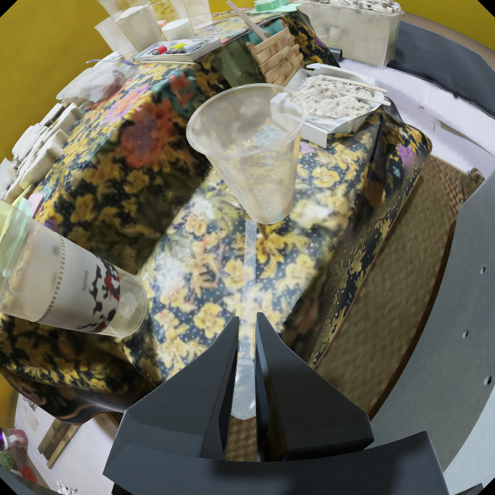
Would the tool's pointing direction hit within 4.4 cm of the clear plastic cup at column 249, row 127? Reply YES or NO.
NO
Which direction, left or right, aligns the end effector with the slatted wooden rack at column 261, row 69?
Right
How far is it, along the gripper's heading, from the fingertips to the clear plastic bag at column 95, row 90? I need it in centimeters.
~15.9 cm
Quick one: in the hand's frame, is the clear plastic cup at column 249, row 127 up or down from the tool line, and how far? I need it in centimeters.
Up: 9.9 cm
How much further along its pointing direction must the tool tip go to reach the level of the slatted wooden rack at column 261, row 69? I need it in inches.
~9.7 in
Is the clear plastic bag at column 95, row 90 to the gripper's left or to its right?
Left
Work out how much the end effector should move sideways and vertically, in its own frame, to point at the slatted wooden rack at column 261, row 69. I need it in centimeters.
Right: 1.2 cm and up: 19.7 cm
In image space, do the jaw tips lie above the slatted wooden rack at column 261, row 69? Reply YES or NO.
NO
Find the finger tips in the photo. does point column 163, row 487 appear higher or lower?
Lower
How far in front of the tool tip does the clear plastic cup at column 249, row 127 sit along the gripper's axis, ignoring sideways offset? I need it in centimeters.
~12.6 cm
